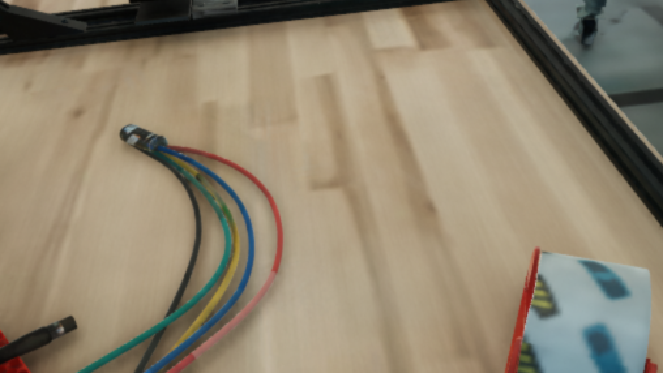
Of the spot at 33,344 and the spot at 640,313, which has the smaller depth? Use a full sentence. Comparing the spot at 33,344 and the spot at 640,313, the smaller distance from the camera belongs to the spot at 640,313.
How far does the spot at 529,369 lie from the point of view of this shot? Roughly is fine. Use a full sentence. Relative to the camera, the spot at 529,369 sits at a depth of 12 inches.
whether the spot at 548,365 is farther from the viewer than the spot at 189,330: no
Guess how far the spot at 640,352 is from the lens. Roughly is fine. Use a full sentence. The spot at 640,352 lies at roughly 12 inches from the camera.
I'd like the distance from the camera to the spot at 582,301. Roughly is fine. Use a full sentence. The spot at 582,301 appears at a camera distance of 12 inches.
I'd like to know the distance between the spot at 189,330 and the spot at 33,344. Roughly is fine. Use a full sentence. The actual distance between the spot at 189,330 and the spot at 33,344 is close to 4 inches.
